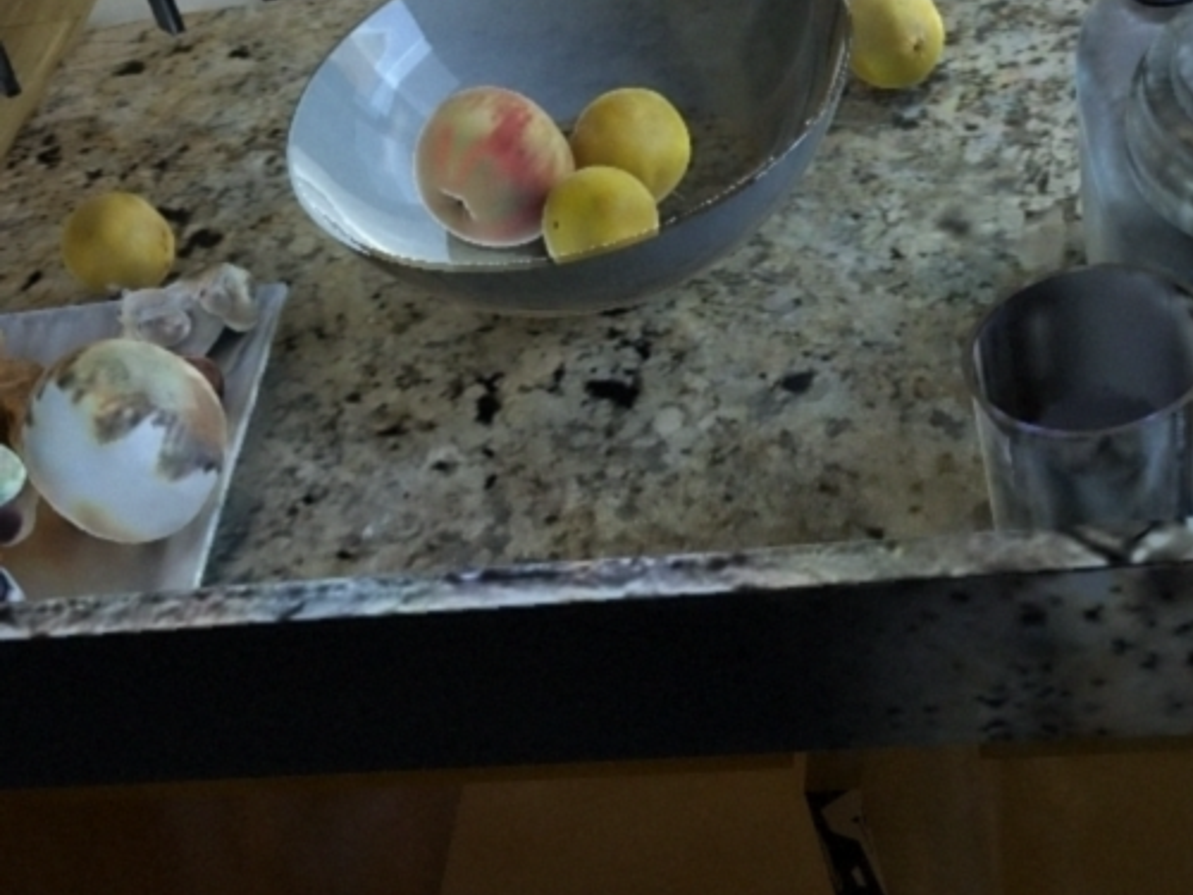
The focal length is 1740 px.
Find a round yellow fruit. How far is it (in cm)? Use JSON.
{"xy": [103, 232], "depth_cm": 96.5}
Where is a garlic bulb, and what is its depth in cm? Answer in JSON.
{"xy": [192, 306], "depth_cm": 91.1}
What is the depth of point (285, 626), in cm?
67.6
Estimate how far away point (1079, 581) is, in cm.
62.0
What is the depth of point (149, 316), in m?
0.899
